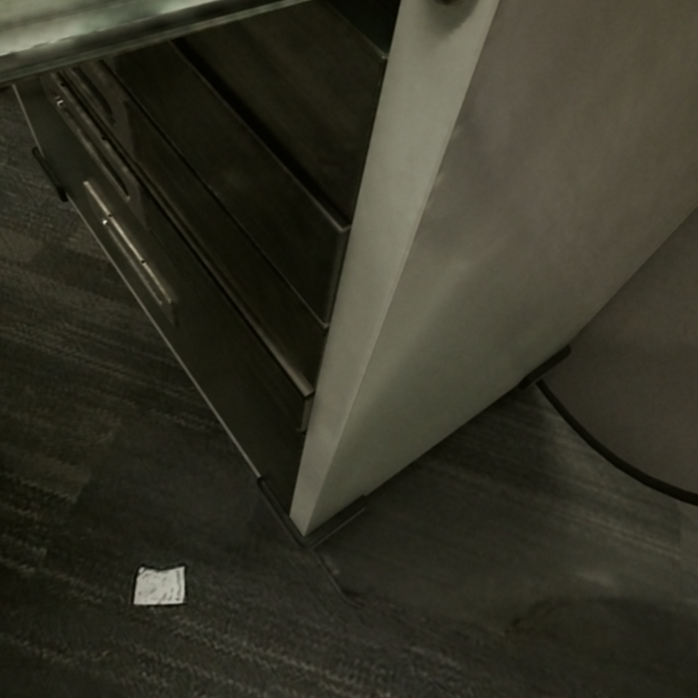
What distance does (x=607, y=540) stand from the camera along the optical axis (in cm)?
87.5

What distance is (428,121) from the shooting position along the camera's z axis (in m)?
0.168

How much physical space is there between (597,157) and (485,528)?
0.698 m

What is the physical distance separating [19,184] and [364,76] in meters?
1.097

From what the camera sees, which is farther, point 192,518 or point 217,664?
point 192,518

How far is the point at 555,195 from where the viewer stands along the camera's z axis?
26.8 cm

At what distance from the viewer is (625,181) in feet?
1.085

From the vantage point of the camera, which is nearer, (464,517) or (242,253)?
(242,253)

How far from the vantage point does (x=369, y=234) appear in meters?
0.223

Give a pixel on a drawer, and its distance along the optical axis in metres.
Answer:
(300,233), 0.265 metres

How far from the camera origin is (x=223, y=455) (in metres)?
0.856

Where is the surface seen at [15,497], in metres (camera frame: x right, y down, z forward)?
(-0.463, 0.206, 0.783)

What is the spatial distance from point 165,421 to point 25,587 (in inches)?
10.96

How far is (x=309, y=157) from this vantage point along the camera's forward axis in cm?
23.6

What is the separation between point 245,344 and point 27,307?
2.266 ft

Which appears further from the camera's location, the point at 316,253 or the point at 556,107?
the point at 316,253

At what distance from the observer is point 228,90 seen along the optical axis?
0.872 feet

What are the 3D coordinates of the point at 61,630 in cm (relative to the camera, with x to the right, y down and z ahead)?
(-36.3, 35.6, 71.2)
